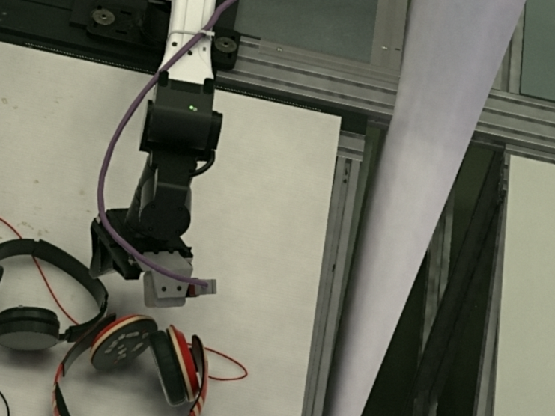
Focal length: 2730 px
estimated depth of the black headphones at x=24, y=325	309 centimeters
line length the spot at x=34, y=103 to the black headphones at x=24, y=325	45 centimeters
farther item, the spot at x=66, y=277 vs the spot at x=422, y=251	the spot at x=66, y=277
